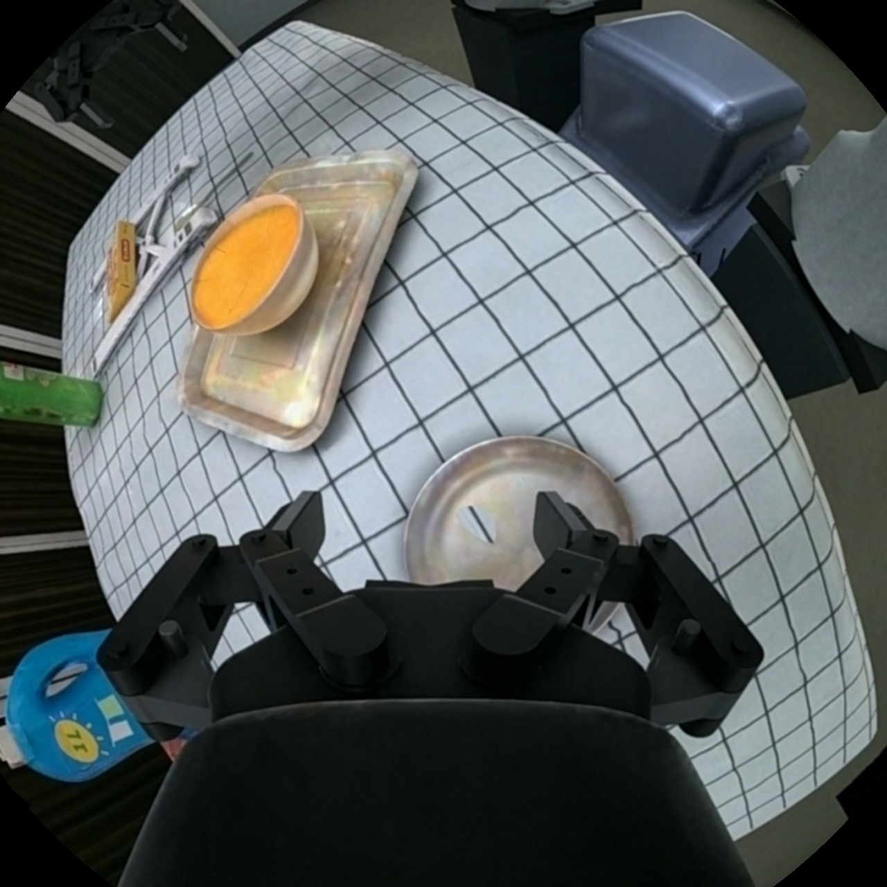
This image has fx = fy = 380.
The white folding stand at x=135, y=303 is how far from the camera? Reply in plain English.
The white folding stand appears at a camera distance of 33.0 centimeters.
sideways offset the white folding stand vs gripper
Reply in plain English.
I need to move sideways to line up with the white folding stand, and the move is 35.6 centimeters to the left.
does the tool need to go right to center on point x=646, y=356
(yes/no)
Yes.
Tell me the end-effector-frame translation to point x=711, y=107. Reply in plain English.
Measured from the fingertips in the gripper's own frame, point x=711, y=107 lies 24.1 centimeters to the right, 30.1 centimeters up and 9.3 centimeters forward.
